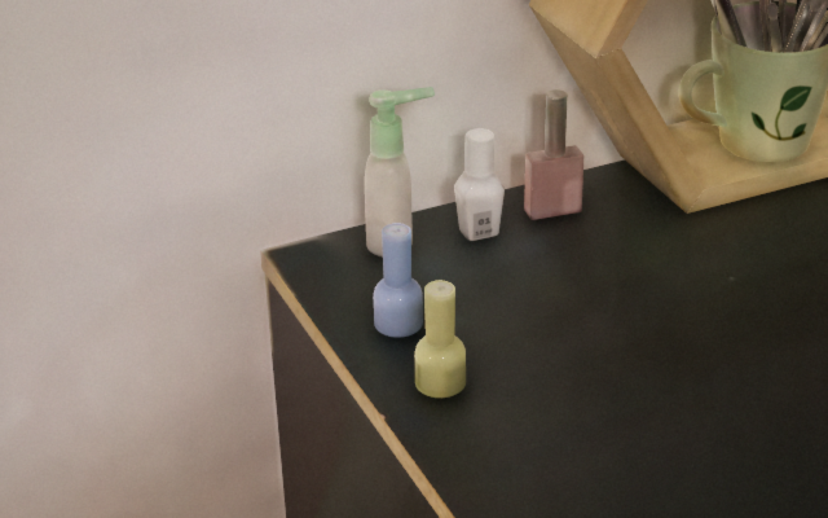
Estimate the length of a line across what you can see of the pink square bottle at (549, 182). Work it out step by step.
Actual size: about 4.0 cm
Edge pixels: (525, 182), (583, 182)
Size in pixels = 583 - 525 = 58 px
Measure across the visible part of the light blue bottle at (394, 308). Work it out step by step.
Actual size: about 3.0 cm
Edge pixels: (374, 308), (423, 308)
Size in pixels = 423 - 374 = 49 px
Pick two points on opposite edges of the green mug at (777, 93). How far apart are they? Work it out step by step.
Actual size: about 8.5 cm
Edge pixels: (711, 59), (818, 115)
Size in pixels = sqrt((818 - 711)^2 + (115 - 59)^2) = 121 px
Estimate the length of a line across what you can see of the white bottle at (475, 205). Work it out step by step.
Actual size: about 3.0 cm
Edge pixels: (457, 205), (501, 205)
Size in pixels = 501 - 457 = 44 px
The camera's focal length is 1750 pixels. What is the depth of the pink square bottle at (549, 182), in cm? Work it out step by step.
Depth = focal length * actual size / size in pixels = 1750 * 4.0 / 58 = 120.7 cm
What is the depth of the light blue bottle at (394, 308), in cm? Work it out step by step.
Depth = focal length * actual size / size in pixels = 1750 * 3.0 / 49 = 107.1 cm
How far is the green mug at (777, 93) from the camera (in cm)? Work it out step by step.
Depth = focal length * actual size / size in pixels = 1750 * 8.5 / 121 = 122.9 cm
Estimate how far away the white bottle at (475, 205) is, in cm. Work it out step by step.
Depth = focal length * actual size / size in pixels = 1750 * 3.0 / 44 = 119.3 cm
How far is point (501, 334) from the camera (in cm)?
107.8
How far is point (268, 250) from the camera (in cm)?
116.5
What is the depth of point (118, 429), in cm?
120.2
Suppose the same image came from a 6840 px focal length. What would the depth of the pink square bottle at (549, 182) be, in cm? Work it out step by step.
Depth = focal length * actual size / size in pixels = 6840 * 4.0 / 58 = 471.7 cm
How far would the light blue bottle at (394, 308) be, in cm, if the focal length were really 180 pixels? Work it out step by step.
Depth = focal length * actual size / size in pixels = 180 * 3.0 / 49 = 11.0 cm
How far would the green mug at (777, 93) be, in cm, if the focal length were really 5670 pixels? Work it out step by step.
Depth = focal length * actual size / size in pixels = 5670 * 8.5 / 121 = 398.3 cm
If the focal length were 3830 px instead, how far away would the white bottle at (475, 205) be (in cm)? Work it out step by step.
Depth = focal length * actual size / size in pixels = 3830 * 3.0 / 44 = 261.1 cm
